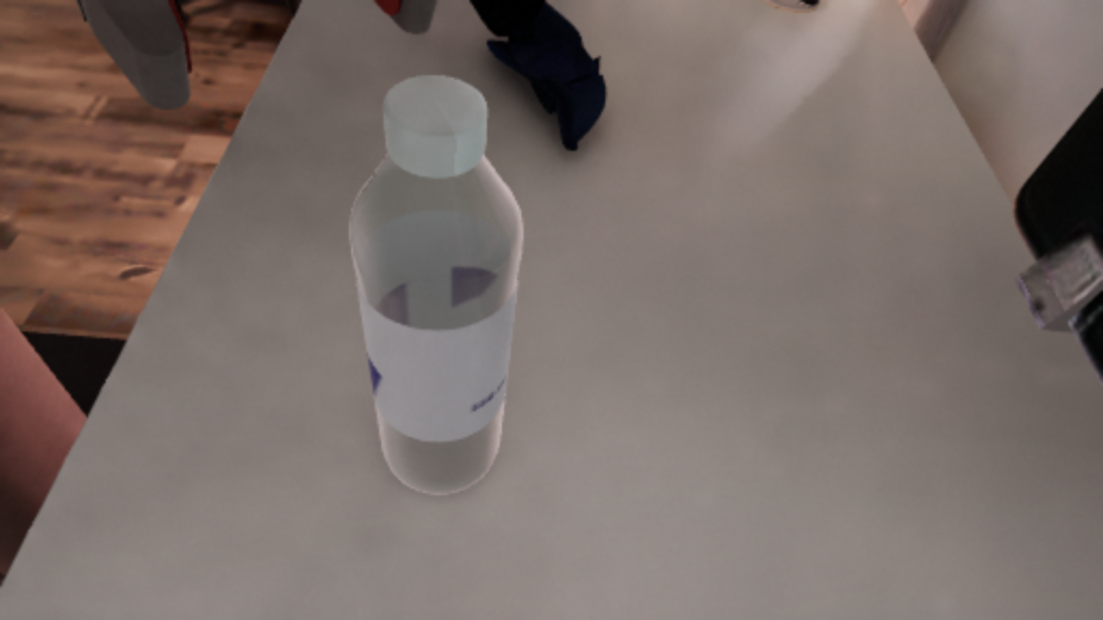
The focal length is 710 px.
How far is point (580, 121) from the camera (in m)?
0.542
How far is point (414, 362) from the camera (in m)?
0.264
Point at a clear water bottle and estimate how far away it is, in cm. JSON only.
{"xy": [442, 442], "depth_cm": 31.2}
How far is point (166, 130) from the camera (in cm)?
162.6
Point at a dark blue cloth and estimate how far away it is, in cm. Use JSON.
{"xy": [563, 69], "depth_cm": 54.4}
